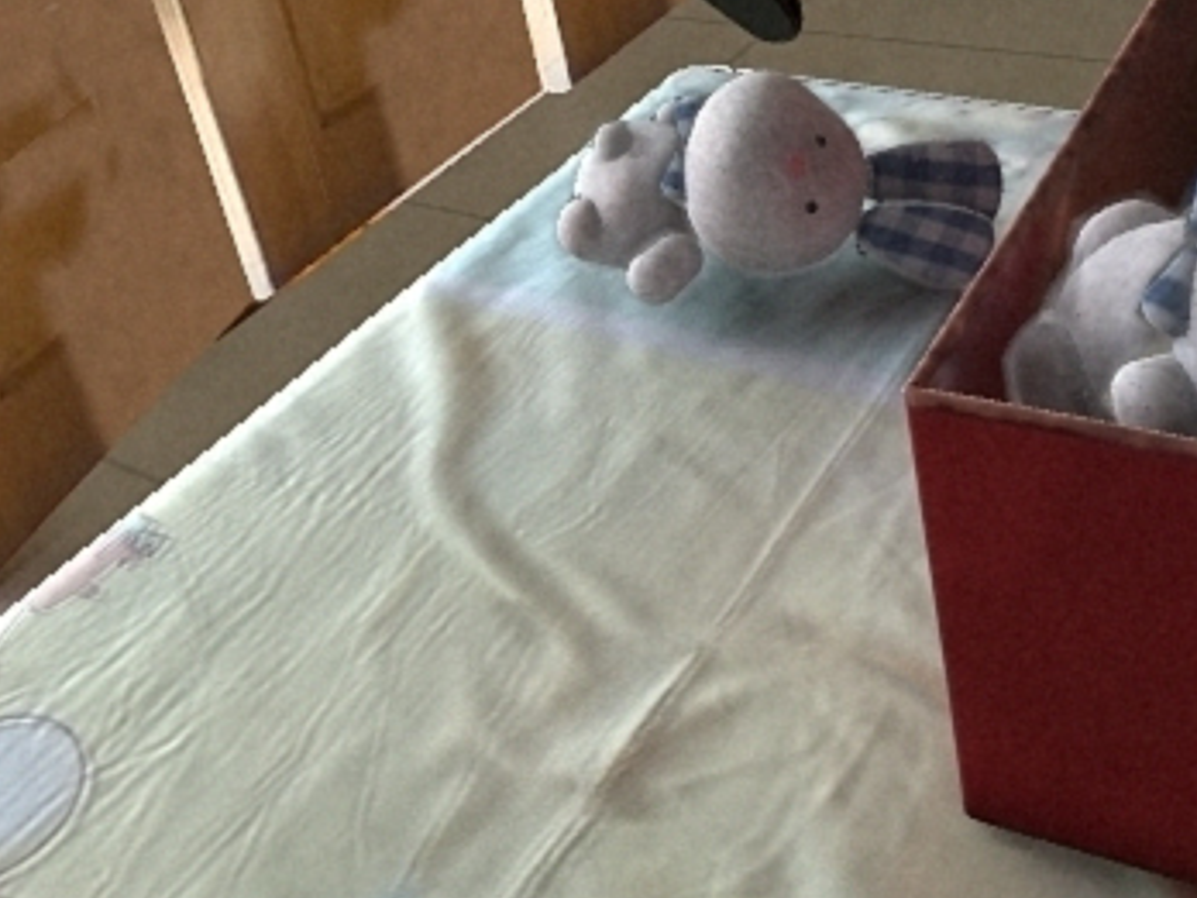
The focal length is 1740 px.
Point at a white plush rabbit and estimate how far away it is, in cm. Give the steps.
Pixel: (930, 211)
Endpoints: (567, 197), (1003, 167)
Span in the image = √((1003 - 567)² + (197 - 167)²) = 437 px
Real span ≈ 15.6 cm
Depth = focal length · real span / span in the image = 1740 · 15.6 / 437 = 62.1 cm
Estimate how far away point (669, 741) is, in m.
0.467
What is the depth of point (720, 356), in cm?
61.4
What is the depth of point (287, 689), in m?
0.521
